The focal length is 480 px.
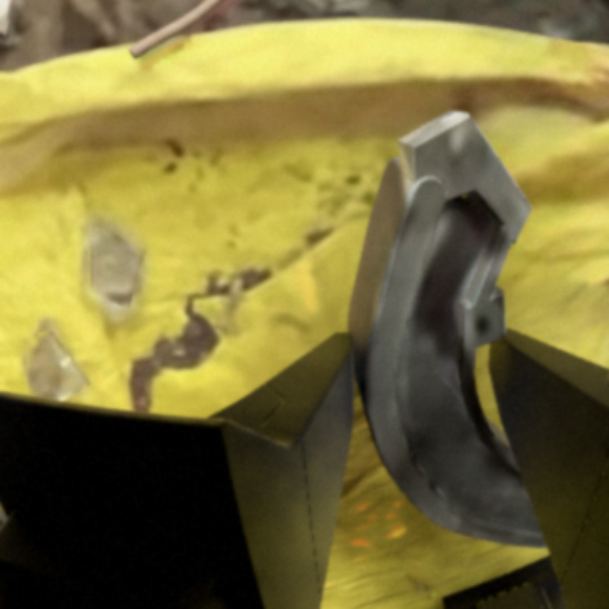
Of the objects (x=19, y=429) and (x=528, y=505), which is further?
(x=528, y=505)

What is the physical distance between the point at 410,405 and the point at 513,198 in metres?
0.049

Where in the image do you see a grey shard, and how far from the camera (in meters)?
(118, 270), 0.134 meters

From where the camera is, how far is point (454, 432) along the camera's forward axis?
10.6 centimetres

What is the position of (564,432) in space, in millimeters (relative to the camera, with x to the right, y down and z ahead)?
(40, 22, 67)

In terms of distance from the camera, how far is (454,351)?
97 millimetres

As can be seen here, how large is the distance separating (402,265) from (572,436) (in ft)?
0.135

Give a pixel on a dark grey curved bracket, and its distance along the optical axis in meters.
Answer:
(446, 464), 0.110 meters

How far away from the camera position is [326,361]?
0.085m

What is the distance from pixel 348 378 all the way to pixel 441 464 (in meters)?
0.040

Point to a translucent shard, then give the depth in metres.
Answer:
(48, 363), 0.143 metres

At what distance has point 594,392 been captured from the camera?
0.061m

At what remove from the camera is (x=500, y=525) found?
0.386ft

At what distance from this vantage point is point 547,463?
0.073 metres

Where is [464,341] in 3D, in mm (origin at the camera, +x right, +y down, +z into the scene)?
(31, 8, 91)

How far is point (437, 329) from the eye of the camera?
9.4cm

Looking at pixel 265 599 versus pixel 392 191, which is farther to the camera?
pixel 392 191

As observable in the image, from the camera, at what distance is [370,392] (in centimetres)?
9.5

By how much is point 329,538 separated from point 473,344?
0.151 ft

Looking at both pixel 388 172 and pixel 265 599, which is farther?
pixel 388 172
